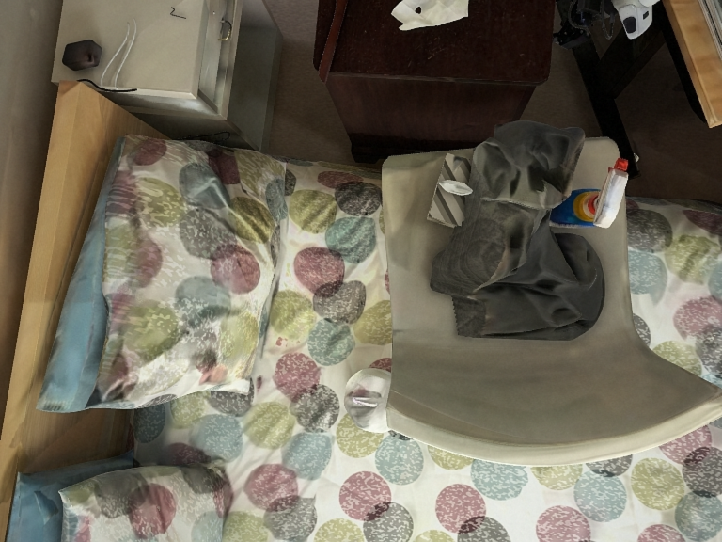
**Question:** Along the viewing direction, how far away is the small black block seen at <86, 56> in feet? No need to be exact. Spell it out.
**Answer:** Four feet

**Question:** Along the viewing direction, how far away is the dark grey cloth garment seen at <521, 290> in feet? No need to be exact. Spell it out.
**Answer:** Four feet

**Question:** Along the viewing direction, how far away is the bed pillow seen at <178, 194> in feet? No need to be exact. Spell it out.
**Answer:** Five feet

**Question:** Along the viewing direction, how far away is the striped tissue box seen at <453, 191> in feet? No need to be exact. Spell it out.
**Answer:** Three feet

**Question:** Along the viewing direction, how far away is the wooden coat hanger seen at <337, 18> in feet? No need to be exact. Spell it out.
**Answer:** Four feet

